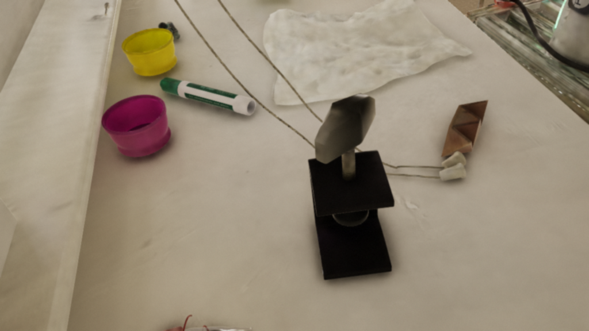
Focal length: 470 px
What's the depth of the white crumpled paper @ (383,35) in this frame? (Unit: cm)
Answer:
54.8
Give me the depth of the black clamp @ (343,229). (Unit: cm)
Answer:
35.1
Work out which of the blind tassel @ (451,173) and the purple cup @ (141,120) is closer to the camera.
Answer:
blind tassel
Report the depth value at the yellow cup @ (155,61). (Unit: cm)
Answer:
53.8
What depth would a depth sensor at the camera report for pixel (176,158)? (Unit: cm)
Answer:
44.3
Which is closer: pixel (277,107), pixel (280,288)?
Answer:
pixel (280,288)
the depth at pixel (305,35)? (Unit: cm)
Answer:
55.6
